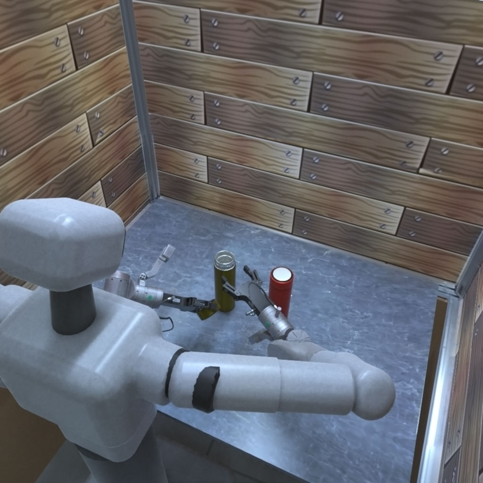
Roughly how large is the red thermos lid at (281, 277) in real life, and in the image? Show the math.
Actual size ≈ 6.8 cm
Edge pixels: (281, 266), (281, 290)
Size in pixels = 290 − 266 = 24 px
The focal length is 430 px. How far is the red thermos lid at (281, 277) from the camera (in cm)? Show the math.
Depth = focal length × actual size / size in pixels = 430 × 6.8 / 24 = 121.8 cm
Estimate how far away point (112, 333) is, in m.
0.703
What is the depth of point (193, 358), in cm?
69.0
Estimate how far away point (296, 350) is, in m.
0.935
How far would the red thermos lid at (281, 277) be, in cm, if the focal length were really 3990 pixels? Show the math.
Depth = focal length × actual size / size in pixels = 3990 × 6.8 / 24 = 1130.5 cm
